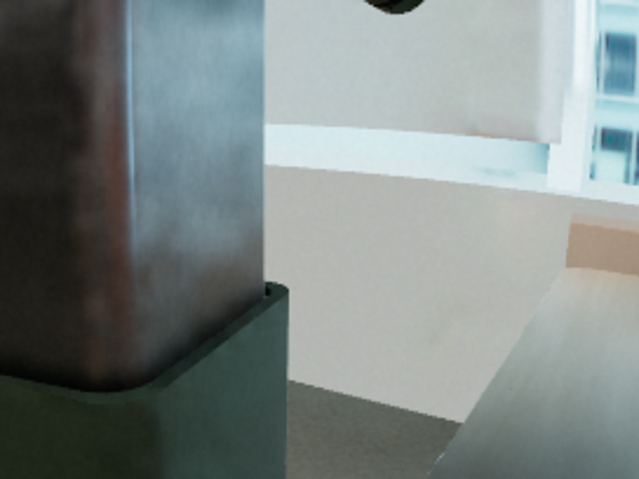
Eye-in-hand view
(1) How far is the spot at pixel (541, 442) from me, looking through this camera?
(A) 27.0 cm
(B) 16.2 cm
(C) 45.0 cm
Solution: C
(2) Is the spot at pixel (189, 275) farther from the camera than the spot at pixel (99, 172), or is it the other way around?
(A) the spot at pixel (99, 172)
(B) the spot at pixel (189, 275)
Solution: B
(3) Distance of the spot at pixel (10, 308) from the lens?
(A) 67.1 cm
(B) 38.2 cm
(C) 21.7 cm
Solution: C
(4) Give me the direct distance from the spot at pixel (541, 442) to the spot at pixel (99, 172).
(A) 35.5 cm
(B) 10.4 cm
(C) 19.3 cm
(D) 5.6 cm
Solution: A
(5) Between the spot at pixel (71, 475) and the spot at pixel (184, 184), what's the distance?
(A) 10.0 cm
(B) 19.5 cm
Solution: A
(6) What's the distance from my viewpoint to the spot at pixel (193, 109)?
(A) 12.0 cm
(B) 24.1 cm
Solution: B
(7) What's the camera depth reading for the spot at pixel (71, 475)?
(A) 21.2 cm
(B) 2.8 cm
(C) 10.8 cm
(D) 5.5 cm
Solution: A
(8) What is the distance between the camera and the spot at pixel (184, 184)?
(A) 23.9 cm
(B) 77.9 cm
(C) 140.7 cm
(D) 43.1 cm
Solution: A
